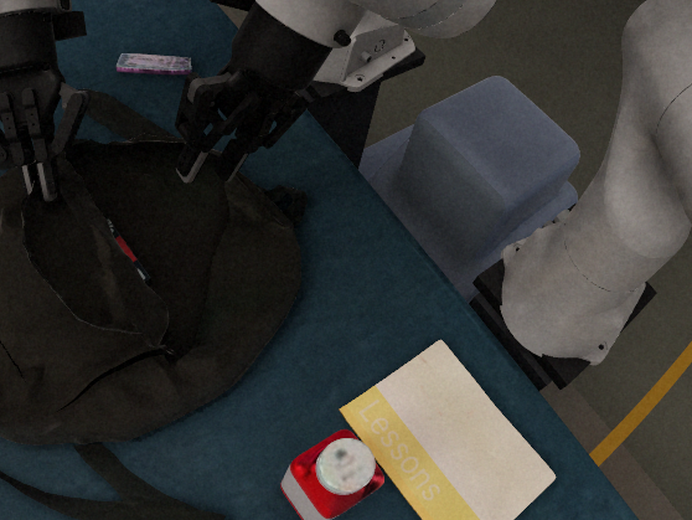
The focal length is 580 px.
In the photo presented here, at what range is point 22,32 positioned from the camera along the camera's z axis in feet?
1.350

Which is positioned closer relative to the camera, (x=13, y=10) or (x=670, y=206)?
(x=13, y=10)

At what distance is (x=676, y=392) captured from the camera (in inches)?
60.29

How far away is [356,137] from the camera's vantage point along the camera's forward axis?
97.8 centimetres

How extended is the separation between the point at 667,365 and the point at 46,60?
174.8 cm

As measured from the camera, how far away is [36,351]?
54.5 centimetres

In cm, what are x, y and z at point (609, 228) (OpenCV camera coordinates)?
(23.8, -1.9, 49.3)

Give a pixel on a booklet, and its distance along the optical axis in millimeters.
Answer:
[447, 470], 581 millimeters

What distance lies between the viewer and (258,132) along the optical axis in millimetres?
500

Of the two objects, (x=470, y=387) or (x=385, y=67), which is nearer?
(x=470, y=387)

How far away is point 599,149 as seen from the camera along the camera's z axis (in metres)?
1.972

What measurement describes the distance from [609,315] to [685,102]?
0.891ft

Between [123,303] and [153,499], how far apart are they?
7.98 inches

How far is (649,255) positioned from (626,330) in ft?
4.209

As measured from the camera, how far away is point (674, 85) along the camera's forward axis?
1.272ft

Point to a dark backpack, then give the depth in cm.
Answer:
(47, 294), 55.7 cm

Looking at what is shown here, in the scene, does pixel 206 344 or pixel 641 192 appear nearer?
pixel 641 192

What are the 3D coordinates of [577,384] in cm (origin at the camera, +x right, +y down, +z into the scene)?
(63.3, 35.7, 151.1)

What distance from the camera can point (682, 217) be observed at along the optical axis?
478 mm
